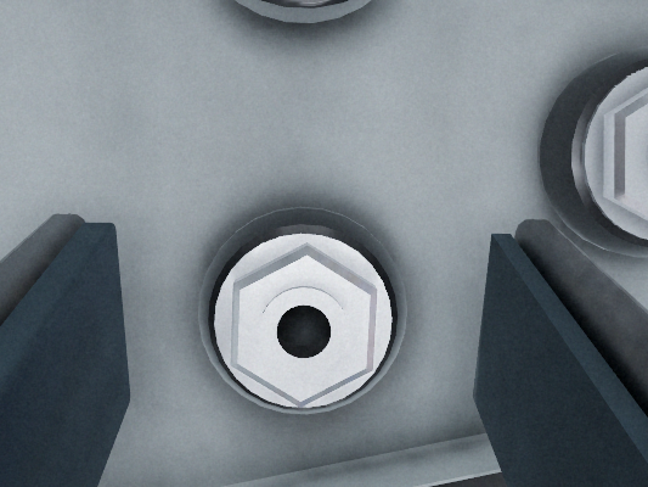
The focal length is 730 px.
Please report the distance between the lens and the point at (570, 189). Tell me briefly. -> Looks like 3.9 inches.
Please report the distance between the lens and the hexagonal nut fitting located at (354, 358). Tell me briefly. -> Looks like 3.7 inches.
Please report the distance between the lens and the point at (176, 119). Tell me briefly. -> Looks like 4.1 inches.
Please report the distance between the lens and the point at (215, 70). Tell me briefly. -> Looks like 4.1 inches.
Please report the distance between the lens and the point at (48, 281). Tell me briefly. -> Looks like 2.4 inches.
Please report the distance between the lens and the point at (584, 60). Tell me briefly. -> Looks like 4.2 inches.
